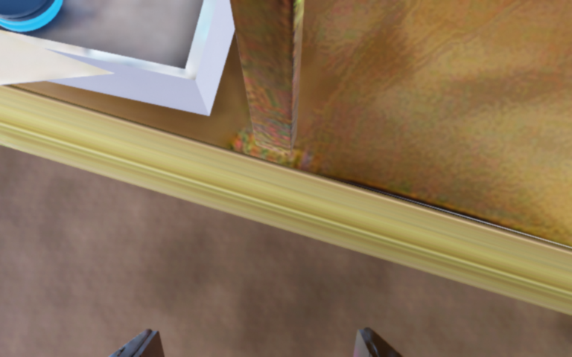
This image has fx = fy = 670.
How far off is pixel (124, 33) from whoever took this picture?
39 centimetres
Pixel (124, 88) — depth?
37 centimetres
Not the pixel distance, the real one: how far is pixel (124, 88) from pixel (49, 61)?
5 centimetres
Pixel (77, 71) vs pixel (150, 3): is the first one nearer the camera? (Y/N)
Y
